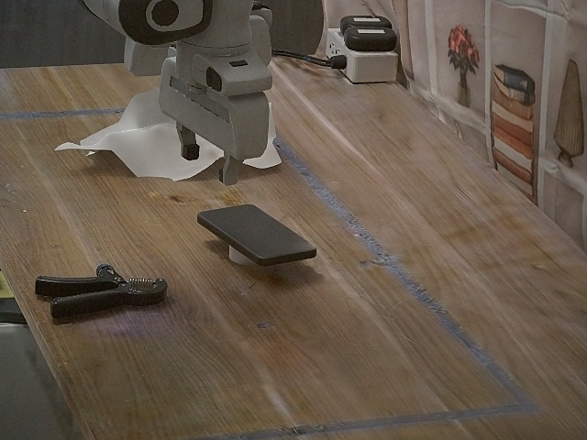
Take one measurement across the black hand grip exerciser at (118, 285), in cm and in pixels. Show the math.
Real size ~ 13.9 cm
Edge pixels: (46, 296), (163, 279)
Size in the image = sqrt((163 - 46)**2 + (296 - 279)**2) = 118 px
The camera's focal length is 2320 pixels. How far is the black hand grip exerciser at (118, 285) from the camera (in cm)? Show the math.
Depth = focal length * real size / size in the image = 2320 * 13.9 / 118 = 273.3 cm
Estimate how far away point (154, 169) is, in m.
3.134
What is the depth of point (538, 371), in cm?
261.4
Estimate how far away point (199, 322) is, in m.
2.693
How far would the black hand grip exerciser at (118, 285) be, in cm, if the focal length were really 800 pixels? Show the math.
Depth = focal length * real size / size in the image = 800 * 13.9 / 118 = 94.2 cm
